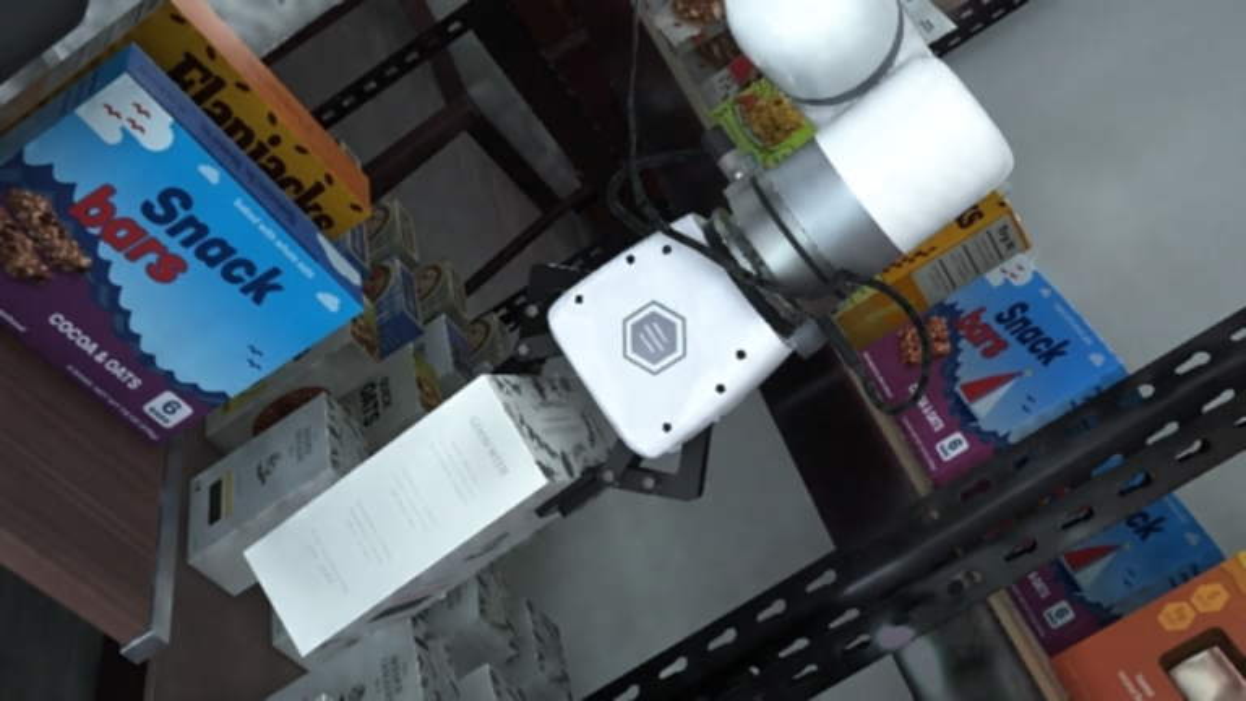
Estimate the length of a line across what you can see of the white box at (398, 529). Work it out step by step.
Actual size ≈ 20.3 cm
Opposite edges: (277, 613), (582, 402)
Size in pixels = √((582 - 277)² + (613 - 402)²) = 371 px
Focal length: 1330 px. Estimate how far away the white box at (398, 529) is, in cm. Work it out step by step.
Distance from the camera = focal length · actual size / size in pixels = 1330 · 20.3 / 371 = 72.8 cm
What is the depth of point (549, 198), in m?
2.478
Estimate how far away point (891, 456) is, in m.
0.848
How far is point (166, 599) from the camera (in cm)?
62.6
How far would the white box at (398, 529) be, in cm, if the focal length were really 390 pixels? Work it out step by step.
Distance from the camera = focal length · actual size / size in pixels = 390 · 20.3 / 371 = 21.3 cm
